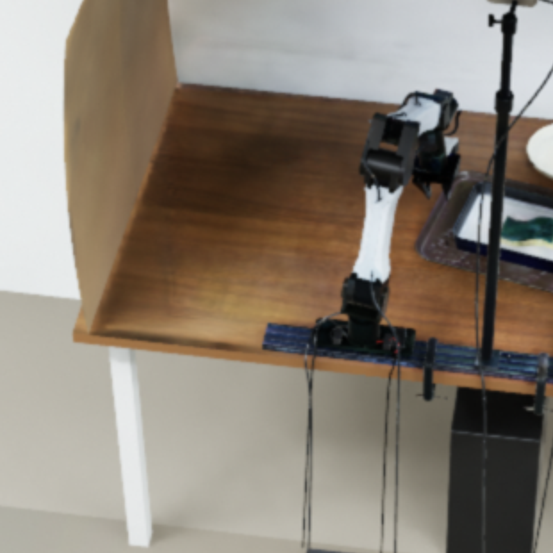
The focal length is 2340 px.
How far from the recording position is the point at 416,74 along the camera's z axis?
5.15m

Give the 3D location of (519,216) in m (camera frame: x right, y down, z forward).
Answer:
(0.512, -0.126, 4.924)

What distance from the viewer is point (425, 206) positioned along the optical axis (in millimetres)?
4977

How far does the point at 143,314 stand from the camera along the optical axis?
476.2cm

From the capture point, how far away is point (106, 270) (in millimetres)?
4815

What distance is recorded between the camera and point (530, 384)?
4598 millimetres

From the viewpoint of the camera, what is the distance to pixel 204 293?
480.2cm

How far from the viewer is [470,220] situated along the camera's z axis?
492.0cm

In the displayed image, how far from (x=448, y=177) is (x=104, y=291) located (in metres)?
0.74

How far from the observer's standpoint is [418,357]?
15.203ft

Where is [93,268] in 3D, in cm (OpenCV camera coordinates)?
(-37.0, -1.6, 472.3)

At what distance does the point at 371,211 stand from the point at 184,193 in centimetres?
65.0

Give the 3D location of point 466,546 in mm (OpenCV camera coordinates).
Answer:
(420, 597, 5195)

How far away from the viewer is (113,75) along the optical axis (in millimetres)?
4706

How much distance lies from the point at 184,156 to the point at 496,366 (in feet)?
3.04
